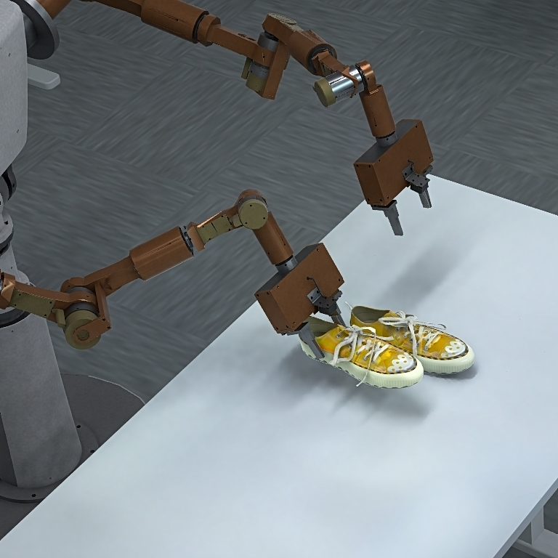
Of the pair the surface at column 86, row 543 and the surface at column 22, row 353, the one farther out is the surface at column 22, row 353.
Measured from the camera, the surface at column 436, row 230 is 356 centimeters away.
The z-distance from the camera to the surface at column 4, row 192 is 339 centimeters.
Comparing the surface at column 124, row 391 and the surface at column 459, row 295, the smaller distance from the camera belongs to the surface at column 459, row 295.
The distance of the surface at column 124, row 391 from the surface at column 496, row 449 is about 112 centimeters.
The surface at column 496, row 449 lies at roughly 306 centimeters from the camera.
